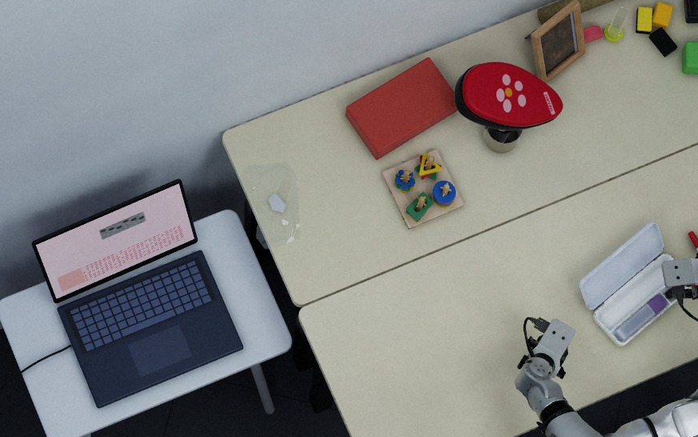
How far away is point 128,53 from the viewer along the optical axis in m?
3.45

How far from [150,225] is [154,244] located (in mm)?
60

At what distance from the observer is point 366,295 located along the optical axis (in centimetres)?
393.4

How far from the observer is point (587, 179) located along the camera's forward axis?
4.03 meters

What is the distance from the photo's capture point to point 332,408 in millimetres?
4649

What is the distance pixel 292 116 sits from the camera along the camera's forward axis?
4034 mm

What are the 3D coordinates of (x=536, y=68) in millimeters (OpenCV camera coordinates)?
(374, -297, 4036)

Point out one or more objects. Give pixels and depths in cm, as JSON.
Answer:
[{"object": "clear plastic bag", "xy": [268, 180], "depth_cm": 398.8}, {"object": "laptop", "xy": [110, 337], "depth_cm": 401.2}, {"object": "red box", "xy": [378, 126], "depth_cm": 398.2}, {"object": "white pencil case", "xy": [646, 285], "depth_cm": 396.5}]

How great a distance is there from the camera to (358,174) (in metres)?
4.01

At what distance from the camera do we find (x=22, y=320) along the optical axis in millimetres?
4029

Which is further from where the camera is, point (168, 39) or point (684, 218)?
point (684, 218)

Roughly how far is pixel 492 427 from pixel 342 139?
64.4cm

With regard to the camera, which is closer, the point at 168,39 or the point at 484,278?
the point at 168,39

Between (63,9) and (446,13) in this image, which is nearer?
(63,9)

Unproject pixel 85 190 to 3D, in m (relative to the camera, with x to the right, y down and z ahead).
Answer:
(-0.522, -0.055, 4.020)

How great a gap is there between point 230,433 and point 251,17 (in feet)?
4.51

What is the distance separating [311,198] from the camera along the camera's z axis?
398.7 cm

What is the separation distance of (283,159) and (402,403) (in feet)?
1.77
